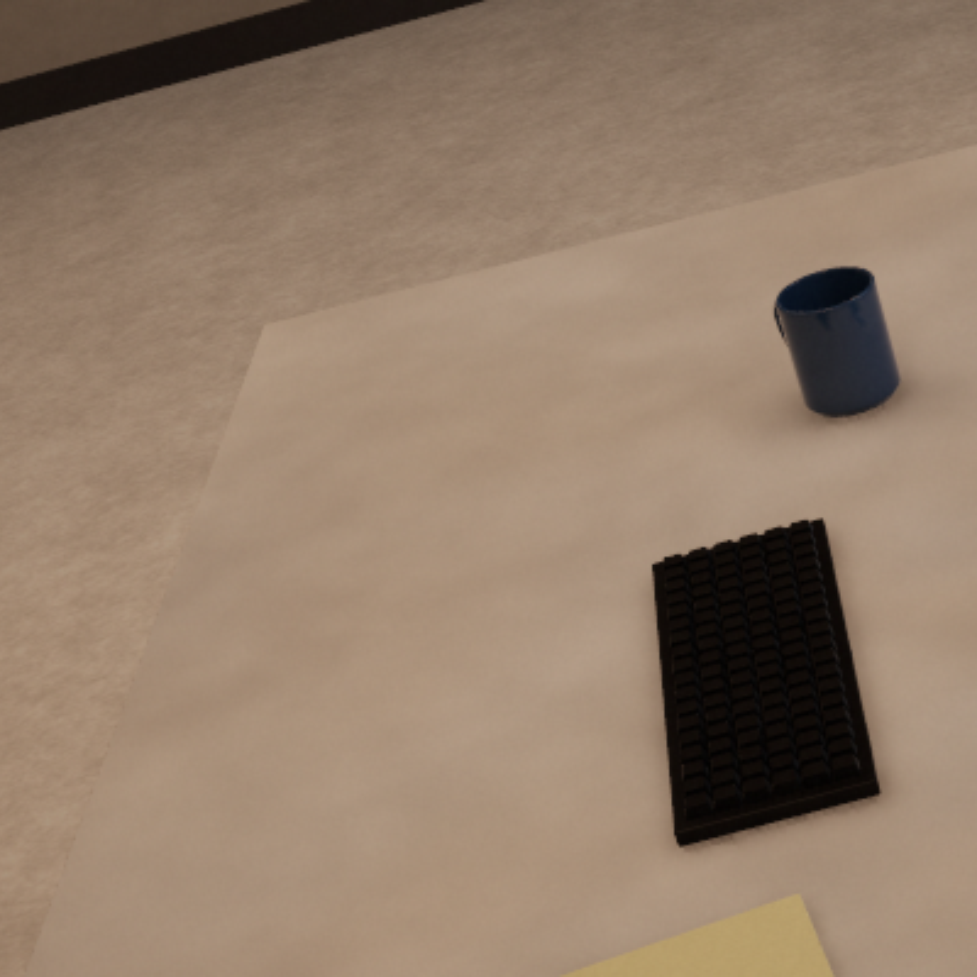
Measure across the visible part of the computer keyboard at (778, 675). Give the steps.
True size ≈ 13.1 cm
Opposite edges: (664, 699), (854, 660)
Apparent size = sqrt((854 - 664)^2 + (699 - 660)^2) = 194 px
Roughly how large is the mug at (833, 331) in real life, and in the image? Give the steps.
True size ≈ 12.2 cm
Opposite edges: (817, 271), (856, 414)
Apparent size = sqrt((856 - 817)^2 + (414 - 271)^2) = 148 px
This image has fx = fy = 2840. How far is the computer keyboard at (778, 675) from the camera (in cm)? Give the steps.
Distance = focal length * true size / apparent size = 2840 * 13.1 / 194 = 191.8 cm
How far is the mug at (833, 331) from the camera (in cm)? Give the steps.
Distance = focal length * true size / apparent size = 2840 * 12.2 / 148 = 234.1 cm
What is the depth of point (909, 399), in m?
2.23
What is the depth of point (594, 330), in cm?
252.6
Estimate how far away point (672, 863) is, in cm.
175.0
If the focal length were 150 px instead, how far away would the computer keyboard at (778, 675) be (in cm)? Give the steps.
Distance = focal length * true size / apparent size = 150 * 13.1 / 194 = 10.1 cm
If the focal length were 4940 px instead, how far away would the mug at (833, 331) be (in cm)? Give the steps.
Distance = focal length * true size / apparent size = 4940 * 12.2 / 148 = 407.2 cm
